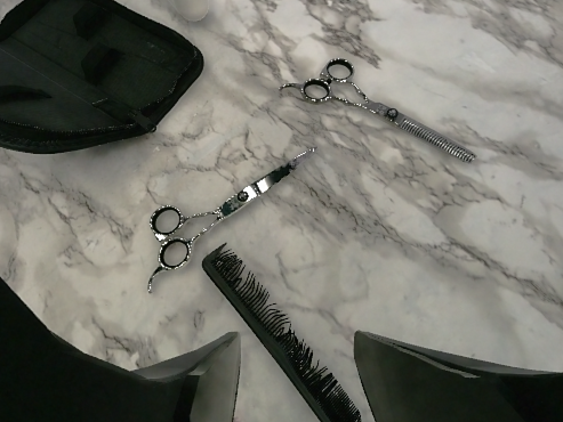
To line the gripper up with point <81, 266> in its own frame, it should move 0.162 m to the left and 0.038 m down.
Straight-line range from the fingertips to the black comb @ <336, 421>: 0.105 m.
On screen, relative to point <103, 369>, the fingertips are higher.
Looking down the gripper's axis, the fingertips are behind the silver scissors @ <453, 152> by 0.132 m.
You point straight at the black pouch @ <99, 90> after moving 0.175 m to the left and 0.088 m up.
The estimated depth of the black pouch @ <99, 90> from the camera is 0.254 m.
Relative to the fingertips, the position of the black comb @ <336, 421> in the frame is lower.
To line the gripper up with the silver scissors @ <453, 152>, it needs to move 0.132 m to the right.
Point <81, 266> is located 0.191 m from the end effector's fingertips.
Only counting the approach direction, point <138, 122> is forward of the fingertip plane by 0.157 m.
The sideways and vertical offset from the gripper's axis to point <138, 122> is 0.125 m to the left and 0.063 m up.
